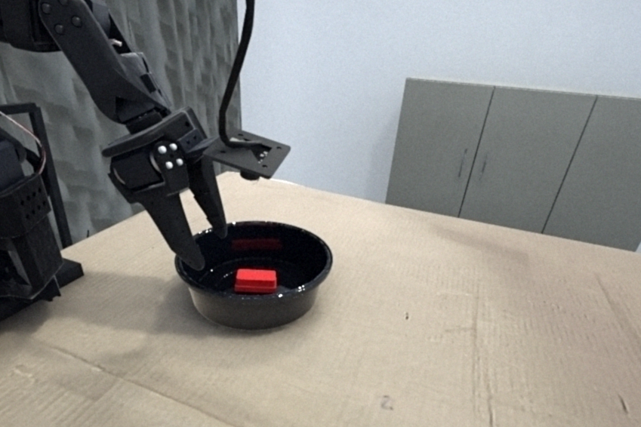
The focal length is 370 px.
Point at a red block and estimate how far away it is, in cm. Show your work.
Location: (253, 279)
Endpoints: (236, 280), (276, 281)
Size in the image = sqrt((276 - 236)^2 + (281 - 280)^2) = 40 px
Actual size ≈ 3.7 cm
Distance = focal length * actual size / size in the image = 370 * 3.7 / 40 = 34.2 cm
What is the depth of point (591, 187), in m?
1.675
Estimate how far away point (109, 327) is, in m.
0.303
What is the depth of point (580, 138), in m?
1.615
